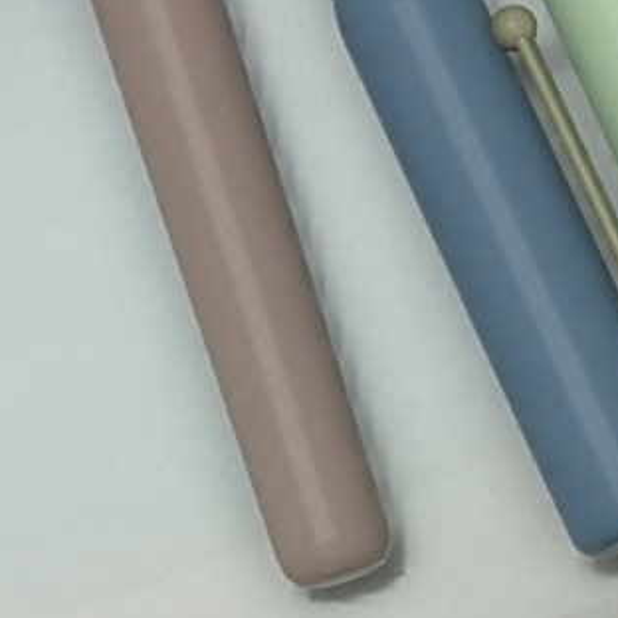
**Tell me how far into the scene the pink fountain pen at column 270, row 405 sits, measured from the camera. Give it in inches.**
22.0 in

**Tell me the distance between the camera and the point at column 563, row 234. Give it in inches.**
22.1 in

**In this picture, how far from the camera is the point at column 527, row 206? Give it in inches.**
22.1 in

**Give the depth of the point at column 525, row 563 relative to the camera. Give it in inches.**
22.4 in

